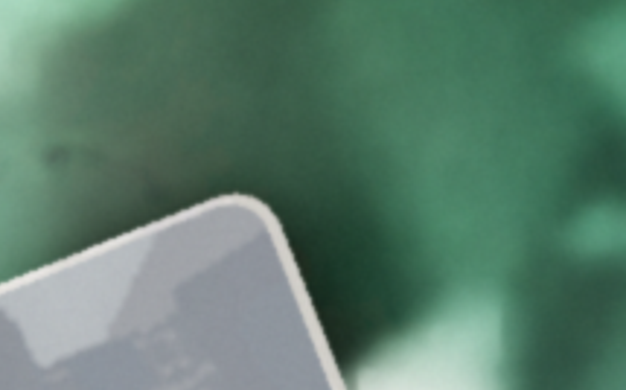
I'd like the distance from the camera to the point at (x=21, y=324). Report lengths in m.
0.115m

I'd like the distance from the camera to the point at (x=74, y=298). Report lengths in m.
0.115m

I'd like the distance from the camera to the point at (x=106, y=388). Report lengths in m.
0.112m

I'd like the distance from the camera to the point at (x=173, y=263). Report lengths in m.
0.116m

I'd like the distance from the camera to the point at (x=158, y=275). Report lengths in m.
0.116m

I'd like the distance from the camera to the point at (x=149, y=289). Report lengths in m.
0.115m

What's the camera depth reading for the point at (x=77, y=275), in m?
0.116m

